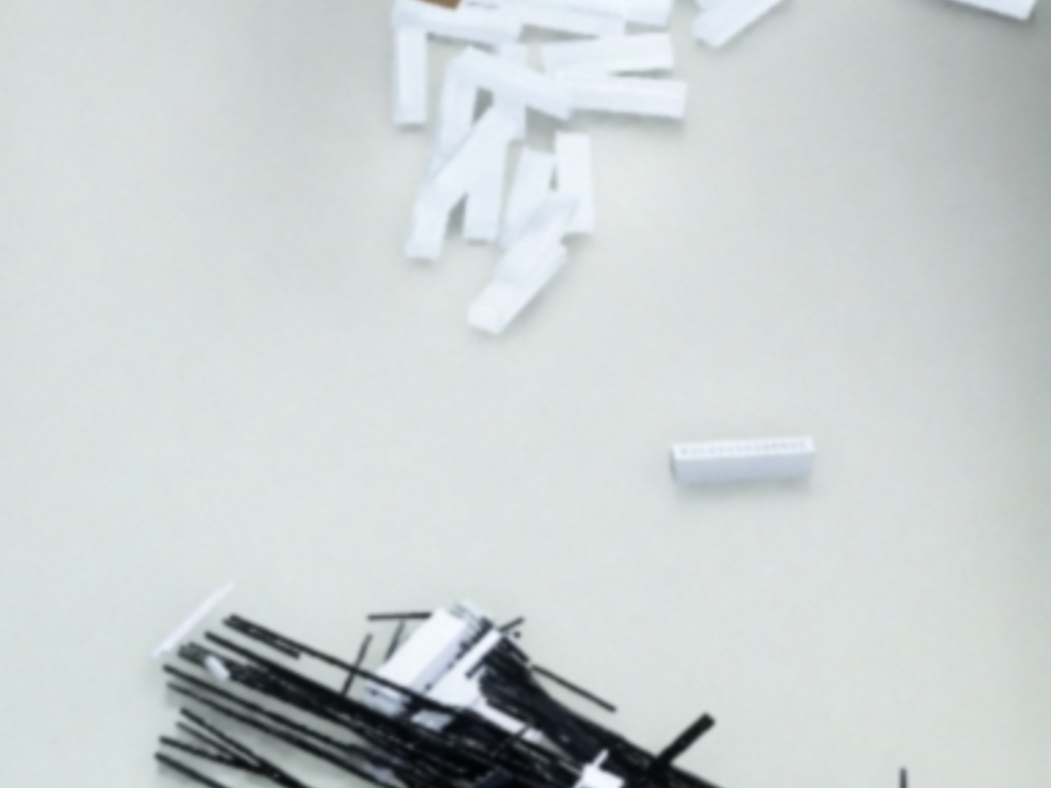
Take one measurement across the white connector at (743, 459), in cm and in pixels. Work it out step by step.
Physical span ≈ 3.1 cm
Opposite edges: (673, 464), (815, 455)
Span in pixels = √((815 − 673)² + (464 − 455)²) = 142 px
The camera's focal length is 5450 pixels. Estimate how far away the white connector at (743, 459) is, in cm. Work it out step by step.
Distance = focal length × physical span ÷ span in pixels = 5450 × 3.1 ÷ 142 = 119.0 cm
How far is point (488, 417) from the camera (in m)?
1.213
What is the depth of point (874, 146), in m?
1.283
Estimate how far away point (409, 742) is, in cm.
112.2
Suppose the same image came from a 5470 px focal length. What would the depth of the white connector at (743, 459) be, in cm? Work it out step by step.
Distance = focal length × physical span ÷ span in pixels = 5470 × 3.1 ÷ 142 = 119.4 cm
